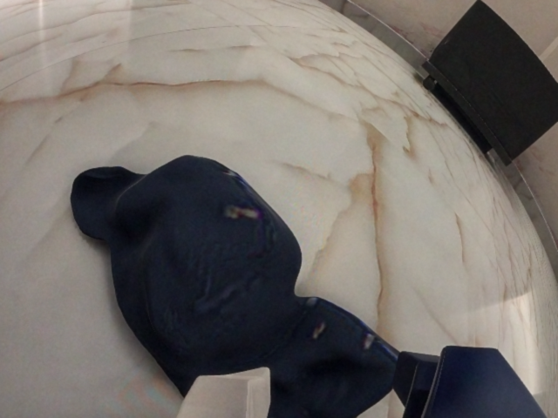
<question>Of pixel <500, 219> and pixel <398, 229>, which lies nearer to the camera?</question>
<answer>Out of pixel <500, 219> and pixel <398, 229>, closest to the camera is pixel <398, 229>.</answer>
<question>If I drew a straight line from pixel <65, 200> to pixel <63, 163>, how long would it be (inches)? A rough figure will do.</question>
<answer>A string stretched from pixel <65, 200> to pixel <63, 163> would measure 1 in.</answer>
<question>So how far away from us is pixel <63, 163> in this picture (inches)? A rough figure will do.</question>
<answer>The range from the camera to pixel <63, 163> is 4 in.</answer>
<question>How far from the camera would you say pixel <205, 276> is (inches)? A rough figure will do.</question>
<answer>Looking through the camera, pixel <205, 276> is about 3 in away.</answer>
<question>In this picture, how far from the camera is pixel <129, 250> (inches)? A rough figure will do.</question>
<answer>In this image, the depth of pixel <129, 250> is roughly 4 in.</answer>
